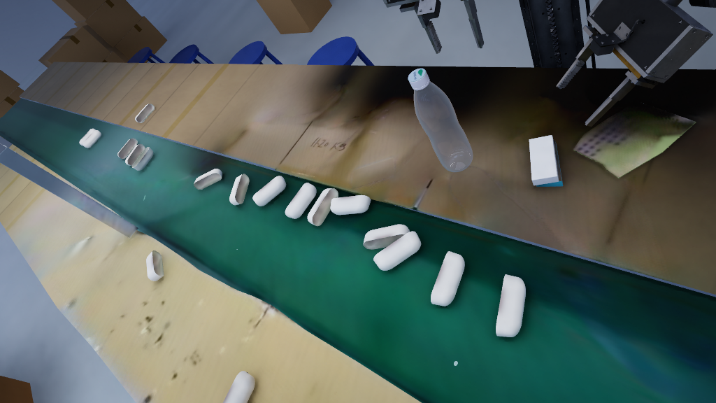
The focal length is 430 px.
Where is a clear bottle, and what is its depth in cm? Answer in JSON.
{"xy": [431, 108], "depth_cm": 82.0}
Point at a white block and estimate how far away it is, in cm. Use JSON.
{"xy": [541, 168], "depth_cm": 82.4}
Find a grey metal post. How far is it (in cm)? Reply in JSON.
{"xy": [29, 172], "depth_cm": 124.9}
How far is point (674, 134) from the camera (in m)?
0.77
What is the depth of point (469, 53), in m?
2.39
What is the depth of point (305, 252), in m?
1.08
